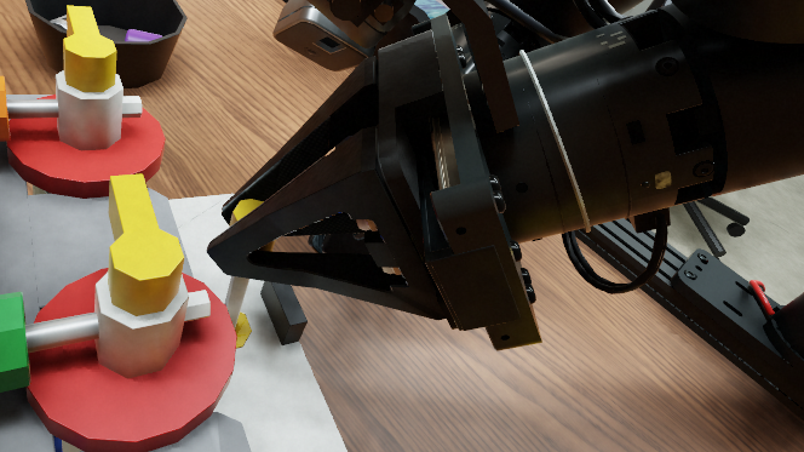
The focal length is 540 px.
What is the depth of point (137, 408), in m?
0.131
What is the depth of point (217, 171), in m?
0.419
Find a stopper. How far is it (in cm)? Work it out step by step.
Position in the image: (135, 321)
Endpoints: (75, 446), (183, 255)
Span in the image = √((183 − 75)² + (446 − 255)²) = 219 px
True span ≈ 5.2 cm
Distance = focal length × true span / span in the image = 540 × 5.2 / 219 = 12.8 cm
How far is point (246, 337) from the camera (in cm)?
24.4
